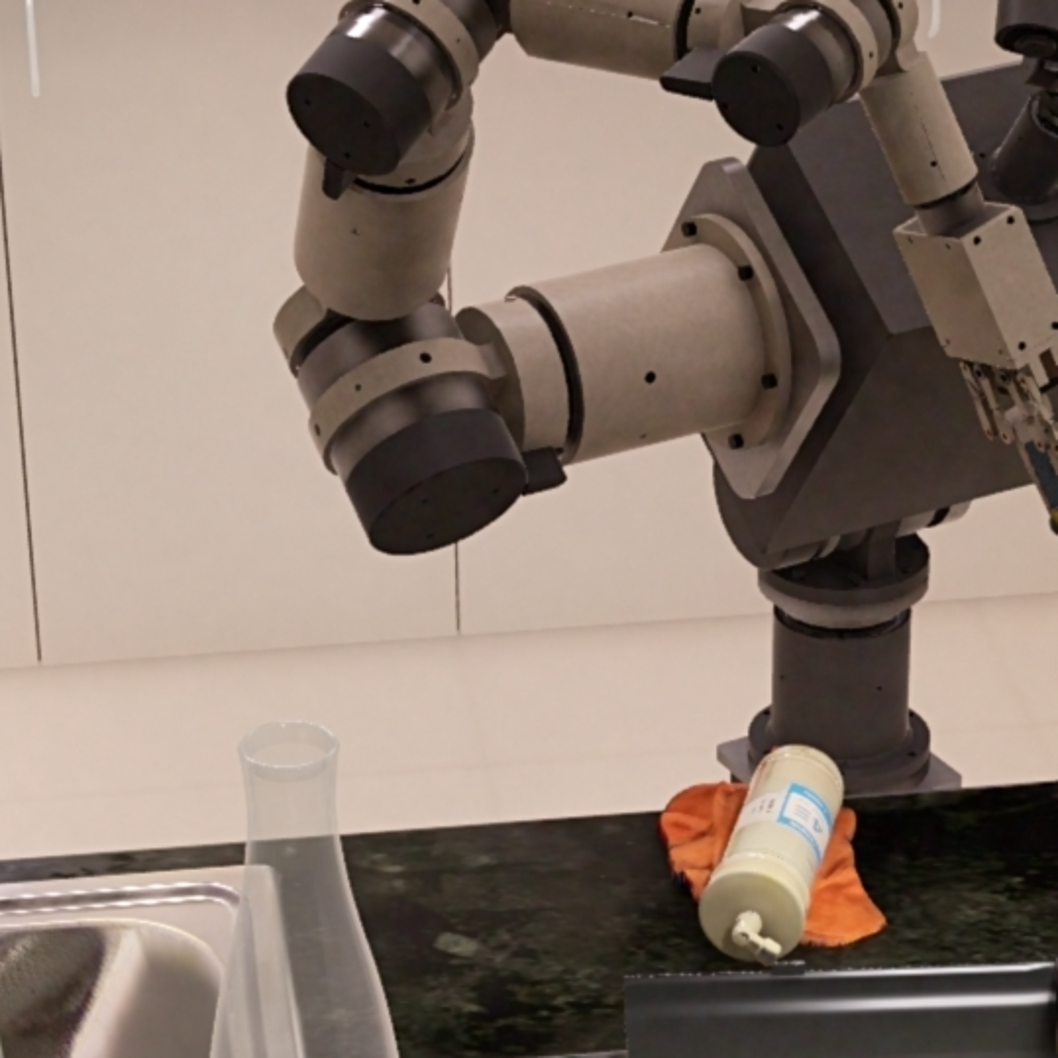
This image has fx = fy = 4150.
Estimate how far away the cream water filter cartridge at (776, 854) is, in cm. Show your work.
Real span ≈ 5.7 cm
Edges: (732, 835), (818, 872)
Span in pixels = √((818 - 732)² + (872 - 835)²) = 94 px
Depth = focal length × real span / span in pixels = 4150 × 5.7 / 94 = 251.6 cm
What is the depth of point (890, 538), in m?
2.95
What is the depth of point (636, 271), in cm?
263.8
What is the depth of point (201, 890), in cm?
258.4
